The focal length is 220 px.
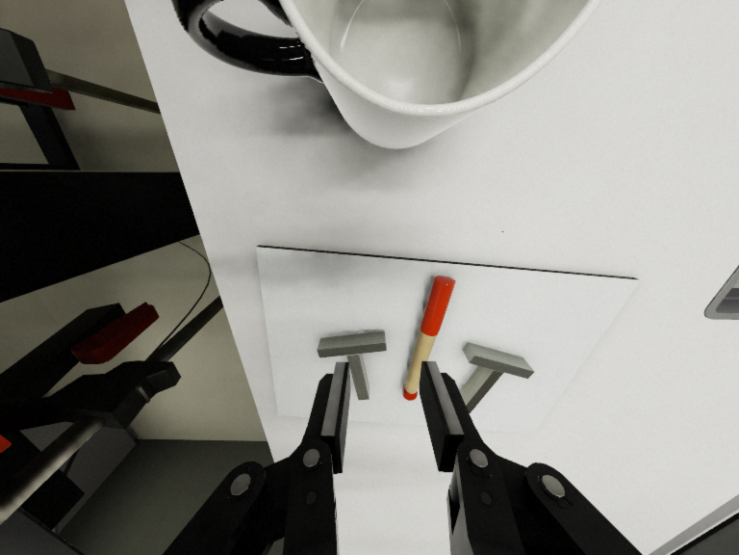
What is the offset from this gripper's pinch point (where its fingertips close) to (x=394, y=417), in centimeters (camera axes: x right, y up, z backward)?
(2.1, -10.9, -14.0)

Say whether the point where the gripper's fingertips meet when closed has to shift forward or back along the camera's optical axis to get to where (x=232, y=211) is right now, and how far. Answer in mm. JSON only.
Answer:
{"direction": "forward", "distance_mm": 49}

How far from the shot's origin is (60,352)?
0.188m

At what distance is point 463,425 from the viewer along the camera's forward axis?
0.083 m

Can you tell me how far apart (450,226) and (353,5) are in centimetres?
13.2

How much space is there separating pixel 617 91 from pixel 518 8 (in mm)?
104

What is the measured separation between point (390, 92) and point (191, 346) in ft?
4.907

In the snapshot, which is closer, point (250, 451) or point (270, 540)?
point (270, 540)

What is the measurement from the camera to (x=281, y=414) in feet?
0.834

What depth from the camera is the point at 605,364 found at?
222mm

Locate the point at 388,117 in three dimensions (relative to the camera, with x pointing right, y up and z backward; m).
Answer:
(0.005, 0.046, -0.064)

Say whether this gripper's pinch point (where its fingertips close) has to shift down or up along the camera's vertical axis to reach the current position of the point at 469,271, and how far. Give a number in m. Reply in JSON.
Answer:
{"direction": "up", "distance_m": 0.056}

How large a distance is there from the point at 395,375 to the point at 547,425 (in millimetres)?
205

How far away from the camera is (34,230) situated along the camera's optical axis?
0.173 meters

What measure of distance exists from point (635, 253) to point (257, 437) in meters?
2.007

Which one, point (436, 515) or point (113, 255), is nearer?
point (113, 255)

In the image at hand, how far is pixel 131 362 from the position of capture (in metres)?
0.178

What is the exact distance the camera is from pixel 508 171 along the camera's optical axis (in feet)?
0.488

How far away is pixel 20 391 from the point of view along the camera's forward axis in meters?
0.159

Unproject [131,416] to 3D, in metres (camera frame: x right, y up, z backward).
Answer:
(-0.166, -0.097, -0.155)

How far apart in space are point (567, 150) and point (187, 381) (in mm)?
1787

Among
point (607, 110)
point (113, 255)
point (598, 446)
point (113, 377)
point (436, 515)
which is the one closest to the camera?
point (607, 110)

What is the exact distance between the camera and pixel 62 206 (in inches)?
7.37

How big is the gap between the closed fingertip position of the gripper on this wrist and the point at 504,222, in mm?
138

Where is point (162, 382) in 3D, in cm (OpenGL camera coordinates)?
(-16.2, -8.2, -17.4)

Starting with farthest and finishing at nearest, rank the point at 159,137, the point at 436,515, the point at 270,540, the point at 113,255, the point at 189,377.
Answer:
1. the point at 189,377
2. the point at 159,137
3. the point at 436,515
4. the point at 113,255
5. the point at 270,540

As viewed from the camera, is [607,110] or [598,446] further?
[598,446]
